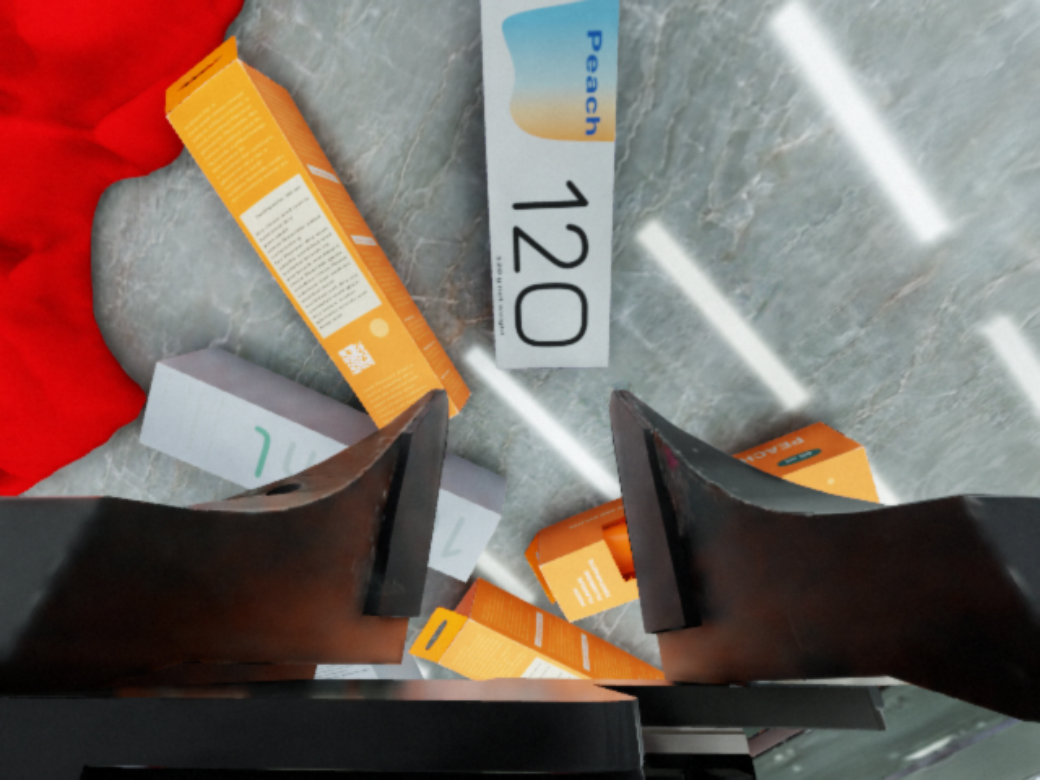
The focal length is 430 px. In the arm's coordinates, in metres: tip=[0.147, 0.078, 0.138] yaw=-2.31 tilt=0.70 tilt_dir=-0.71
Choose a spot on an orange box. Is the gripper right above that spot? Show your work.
Orange box: pixel (350, 303)
Going straight down, the gripper lands at: (529, 354)
Offset right in the picture: about -0.076 m
Offset up in the picture: about 0.021 m
Picture right, in the arm's axes = (cos(yaw), sin(yaw)) = (cos(-2.31), sin(-2.31)) = (-0.674, -0.739)
Picture up, in the arm's axes = (-sin(yaw), cos(yaw)) = (0.739, -0.674)
Move = offset right * picture right + offset up * picture up = -0.076 * (-0.674, -0.739) + 0.021 * (0.739, -0.674) = (0.067, 0.042) m
Target = tip + move = (0.147, 0.078) + (0.067, 0.042) = (0.214, 0.120) m
Length of the move = sqrt(0.067^2 + 0.042^2) = 0.079 m
Lined up (within 0.02 m)? 0.079 >= 0.02, so no
